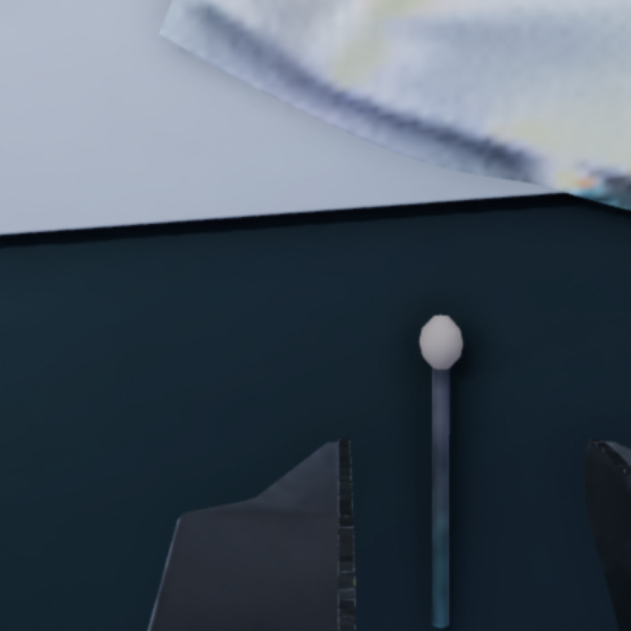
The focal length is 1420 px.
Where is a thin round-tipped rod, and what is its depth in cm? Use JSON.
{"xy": [441, 349], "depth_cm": 18.5}
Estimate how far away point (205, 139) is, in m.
0.187
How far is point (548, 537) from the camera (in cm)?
19.1
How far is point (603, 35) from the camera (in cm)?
17.6
